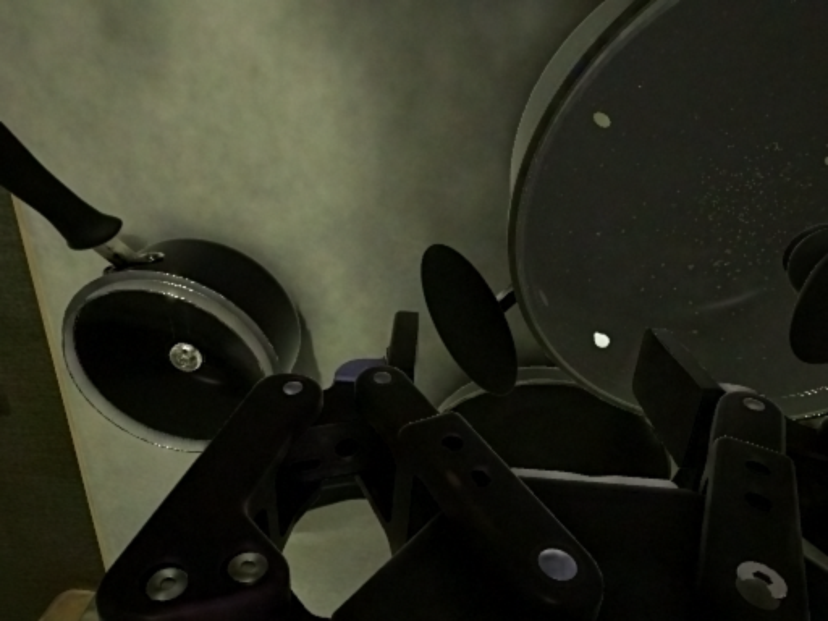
the move, not forward, that aims the claw at the spot at (x=455, y=168)? Tell me briefly.
I'd say 0.7in to the left and 0.7in up.

find the forward offset of the small glass lid seen at (x=146, y=337) from the fingertips along the tool axis
Tell me briefly.
The small glass lid seen at (x=146, y=337) is 7.0in ahead.

How far laterally do the gripper fingers have to travel to be aligned with the small black saucepan seen at (x=272, y=314)? Tell me briefly.
About 5.5in to the left.

Estimate how much forward motion is left before the fingertips draw level with the small black saucepan seen at (x=272, y=314). Tell me briefly.
Around 7.2in to go.

Hey, is the large black pot seen at (x=481, y=332) within 10in of your fingertips right now? Yes or no?
Yes

What advance is still needed to bring the fingertips level with the spot at (x=498, y=238)? Tell me briefly.
Something like 8.3in.

Distance the end effector must still advance to draw even with the spot at (x=455, y=168)? Tell me briefly.
8.1in from the fingertips.

How far does the hand have to reach forward to get level with the spot at (x=403, y=287)? Tell me briefly.
8.7in along the approach axis.

